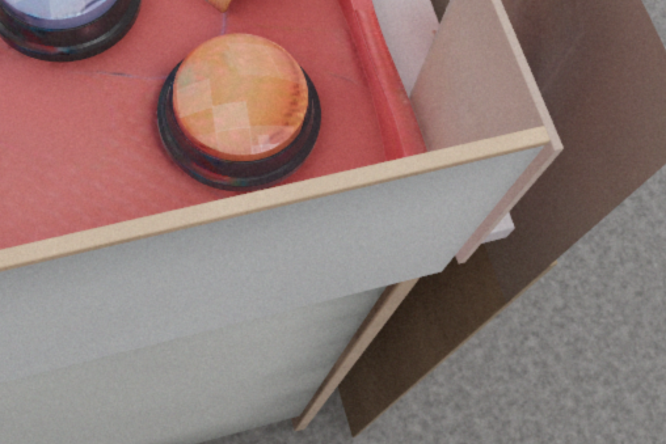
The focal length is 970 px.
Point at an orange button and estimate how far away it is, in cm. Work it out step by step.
Position in the image: (220, 104)
Endpoints: (182, 59), (294, 171)
Size in pixels = √((294 − 182)² + (171 − 59)²) = 158 px
Actual size ≈ 8.3 cm
Distance = focal length × actual size ÷ size in pixels = 970 × 8.3 ÷ 158 = 51.0 cm
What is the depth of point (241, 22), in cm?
55.8
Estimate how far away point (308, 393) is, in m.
0.971
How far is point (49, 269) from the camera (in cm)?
35.8
